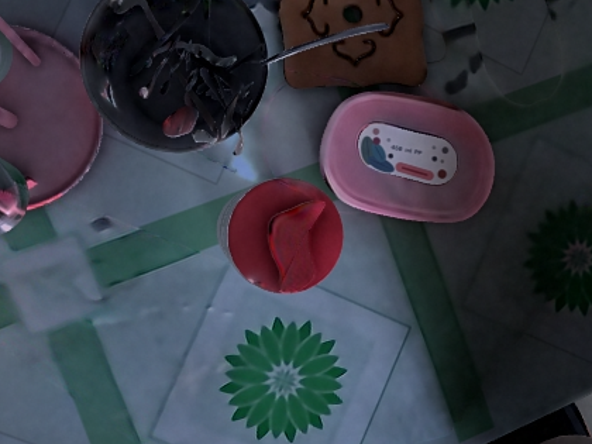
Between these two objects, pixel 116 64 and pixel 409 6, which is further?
pixel 409 6

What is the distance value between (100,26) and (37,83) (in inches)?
5.15

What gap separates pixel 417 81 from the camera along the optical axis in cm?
75.6

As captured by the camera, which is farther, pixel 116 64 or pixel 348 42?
pixel 348 42

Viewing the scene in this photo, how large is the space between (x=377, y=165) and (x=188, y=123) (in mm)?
209

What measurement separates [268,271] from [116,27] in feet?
0.930

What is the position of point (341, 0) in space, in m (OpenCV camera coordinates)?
(0.045, -0.216, 0.745)

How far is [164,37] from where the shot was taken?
66.7 centimetres

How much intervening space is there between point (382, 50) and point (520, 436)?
720 millimetres

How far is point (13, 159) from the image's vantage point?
2.349 ft

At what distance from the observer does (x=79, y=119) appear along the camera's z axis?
0.722 m

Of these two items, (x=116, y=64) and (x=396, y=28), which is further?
(x=396, y=28)

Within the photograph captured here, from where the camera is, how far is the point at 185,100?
0.710 meters

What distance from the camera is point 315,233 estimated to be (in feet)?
1.616

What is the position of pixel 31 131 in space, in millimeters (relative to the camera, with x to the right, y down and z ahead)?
(-239, -82, 717)

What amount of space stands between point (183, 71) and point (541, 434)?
828 millimetres

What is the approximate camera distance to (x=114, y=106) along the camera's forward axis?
0.646 m

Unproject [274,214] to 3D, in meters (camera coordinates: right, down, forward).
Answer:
(-0.014, -0.005, 0.489)

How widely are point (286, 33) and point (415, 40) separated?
0.419 feet

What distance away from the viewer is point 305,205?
47.7cm

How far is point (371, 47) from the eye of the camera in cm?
74.9
